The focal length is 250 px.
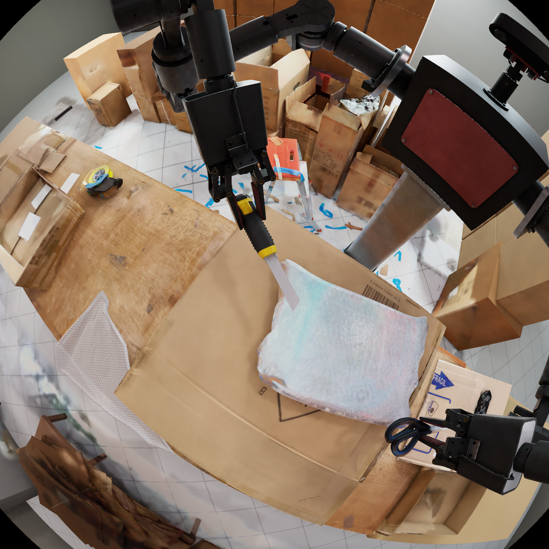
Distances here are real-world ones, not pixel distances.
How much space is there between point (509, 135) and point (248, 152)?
1.532ft

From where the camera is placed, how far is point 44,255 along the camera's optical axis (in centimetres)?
75.3

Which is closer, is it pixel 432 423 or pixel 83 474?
pixel 432 423

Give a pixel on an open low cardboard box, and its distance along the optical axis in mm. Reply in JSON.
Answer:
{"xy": [42, 246], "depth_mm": 740}

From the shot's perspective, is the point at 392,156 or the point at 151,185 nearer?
the point at 151,185

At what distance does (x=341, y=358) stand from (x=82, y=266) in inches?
40.87

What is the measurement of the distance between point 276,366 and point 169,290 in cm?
55.9

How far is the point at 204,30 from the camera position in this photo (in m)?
0.163

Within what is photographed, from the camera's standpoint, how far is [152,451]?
4.360 ft

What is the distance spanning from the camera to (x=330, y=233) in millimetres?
1941

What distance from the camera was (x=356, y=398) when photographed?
1.304 ft

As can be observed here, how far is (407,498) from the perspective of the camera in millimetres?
566

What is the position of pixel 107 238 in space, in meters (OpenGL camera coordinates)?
(-0.703, 0.153, -0.877)

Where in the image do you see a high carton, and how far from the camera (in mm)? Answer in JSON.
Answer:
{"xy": [342, 140], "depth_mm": 1437}

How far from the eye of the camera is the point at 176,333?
0.497 metres

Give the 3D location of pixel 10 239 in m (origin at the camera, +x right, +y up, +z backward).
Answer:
(-1.505, 0.200, -0.831)

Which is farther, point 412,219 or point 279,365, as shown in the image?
point 412,219

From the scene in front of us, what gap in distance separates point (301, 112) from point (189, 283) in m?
1.582

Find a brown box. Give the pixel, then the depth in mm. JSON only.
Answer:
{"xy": [465, 306], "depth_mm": 1309}

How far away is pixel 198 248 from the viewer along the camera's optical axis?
0.883m

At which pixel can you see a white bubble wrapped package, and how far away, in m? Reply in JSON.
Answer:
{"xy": [346, 362], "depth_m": 0.418}
